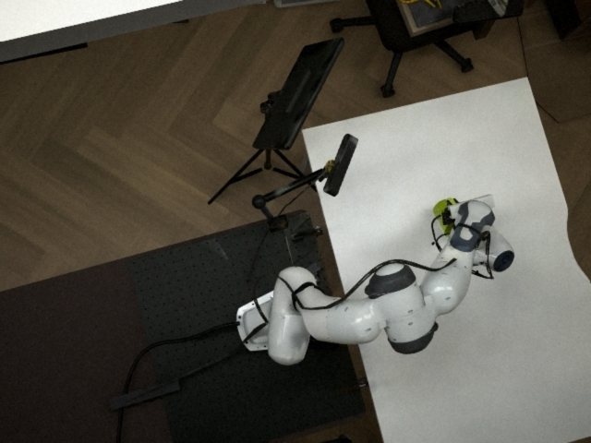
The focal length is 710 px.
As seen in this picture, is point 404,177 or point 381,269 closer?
point 381,269

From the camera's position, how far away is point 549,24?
3.234 metres

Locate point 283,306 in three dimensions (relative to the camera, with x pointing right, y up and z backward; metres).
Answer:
(-0.032, -0.219, -1.810)

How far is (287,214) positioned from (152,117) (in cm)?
109.8

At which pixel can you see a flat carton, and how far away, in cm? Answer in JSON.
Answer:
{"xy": [409, 26], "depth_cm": 268.5}

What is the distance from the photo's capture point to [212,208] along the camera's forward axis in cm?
305.8

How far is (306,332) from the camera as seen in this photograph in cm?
181.7

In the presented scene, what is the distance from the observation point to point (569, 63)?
3210 millimetres

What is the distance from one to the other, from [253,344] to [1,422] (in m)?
0.809

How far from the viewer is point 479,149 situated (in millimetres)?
2386

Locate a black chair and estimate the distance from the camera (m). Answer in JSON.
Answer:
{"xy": [484, 12], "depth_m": 2.553}

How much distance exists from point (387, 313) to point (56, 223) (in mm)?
1875

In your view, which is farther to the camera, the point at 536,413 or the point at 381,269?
the point at 536,413

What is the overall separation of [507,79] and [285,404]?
1.857 m

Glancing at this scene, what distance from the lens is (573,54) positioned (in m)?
3.216

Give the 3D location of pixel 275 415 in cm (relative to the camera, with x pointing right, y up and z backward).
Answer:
(-6.2, -60.2, -219.0)

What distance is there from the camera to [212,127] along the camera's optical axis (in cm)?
311.1

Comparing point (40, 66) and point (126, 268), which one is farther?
point (40, 66)

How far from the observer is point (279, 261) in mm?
2262
